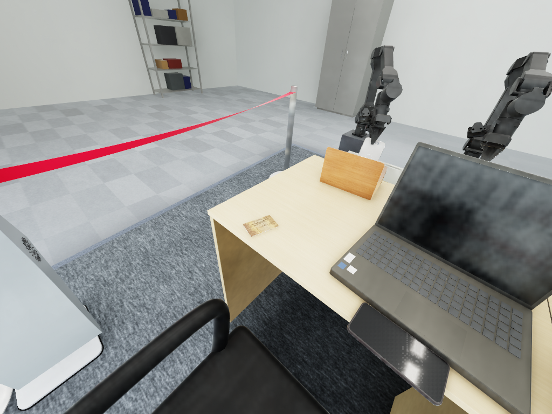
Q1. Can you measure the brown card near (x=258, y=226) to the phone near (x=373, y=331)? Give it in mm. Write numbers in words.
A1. Three hundred forty-three millimetres.

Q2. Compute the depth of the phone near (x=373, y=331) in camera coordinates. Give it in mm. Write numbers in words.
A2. Three hundred seventy millimetres.

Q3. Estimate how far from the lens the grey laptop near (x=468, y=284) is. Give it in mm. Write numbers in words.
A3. Four hundred forty-eight millimetres.

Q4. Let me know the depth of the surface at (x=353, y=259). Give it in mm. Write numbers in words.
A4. Four hundred eighty-three millimetres.

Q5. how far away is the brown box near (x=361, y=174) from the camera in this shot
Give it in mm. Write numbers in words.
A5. Six hundred eighty-one millimetres.

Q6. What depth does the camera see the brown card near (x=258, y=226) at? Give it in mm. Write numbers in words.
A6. Five hundred seventy-four millimetres.

